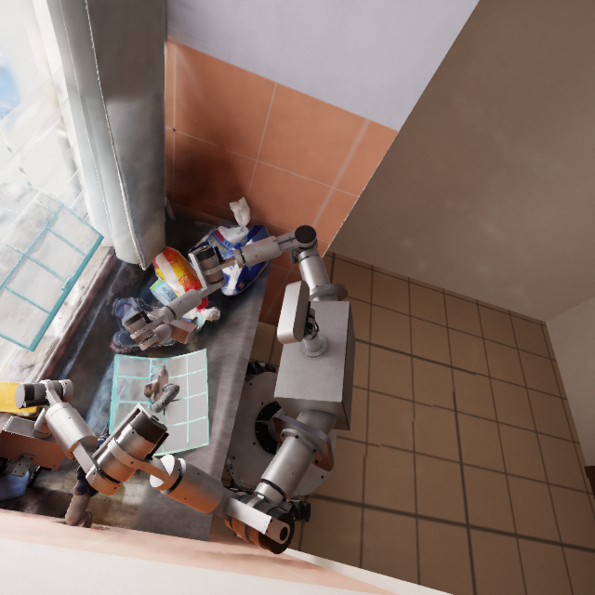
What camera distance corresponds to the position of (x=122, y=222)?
1070 mm

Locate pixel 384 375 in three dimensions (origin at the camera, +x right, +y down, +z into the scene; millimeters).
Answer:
(585, 523, 2385)

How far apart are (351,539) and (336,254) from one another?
187.3 centimetres

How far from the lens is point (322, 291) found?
3.474 ft

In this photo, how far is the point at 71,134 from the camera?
943mm

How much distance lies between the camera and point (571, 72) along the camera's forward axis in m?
1.60

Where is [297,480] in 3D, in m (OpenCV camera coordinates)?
(0.001, 0.415, 0.805)

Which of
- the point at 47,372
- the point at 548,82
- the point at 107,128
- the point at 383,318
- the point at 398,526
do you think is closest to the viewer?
the point at 107,128

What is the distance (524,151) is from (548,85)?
13.28 inches

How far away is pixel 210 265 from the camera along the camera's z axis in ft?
3.55

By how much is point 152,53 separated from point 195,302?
2.007ft

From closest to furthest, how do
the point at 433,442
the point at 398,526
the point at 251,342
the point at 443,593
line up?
1. the point at 443,593
2. the point at 251,342
3. the point at 398,526
4. the point at 433,442

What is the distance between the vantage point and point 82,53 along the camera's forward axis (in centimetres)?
67.6

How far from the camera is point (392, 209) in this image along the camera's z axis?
2381 millimetres

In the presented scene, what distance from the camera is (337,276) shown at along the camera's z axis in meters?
2.70

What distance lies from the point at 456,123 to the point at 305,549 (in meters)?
2.30

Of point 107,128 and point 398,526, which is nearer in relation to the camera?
point 107,128

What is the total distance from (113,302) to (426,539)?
2003mm

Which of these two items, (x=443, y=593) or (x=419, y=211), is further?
(x=419, y=211)

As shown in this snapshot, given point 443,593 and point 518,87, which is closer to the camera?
point 443,593

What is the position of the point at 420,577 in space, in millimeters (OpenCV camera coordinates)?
(638, 1453, 1835)

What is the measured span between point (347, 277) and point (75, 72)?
7.220ft

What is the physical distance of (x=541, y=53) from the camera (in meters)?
1.56
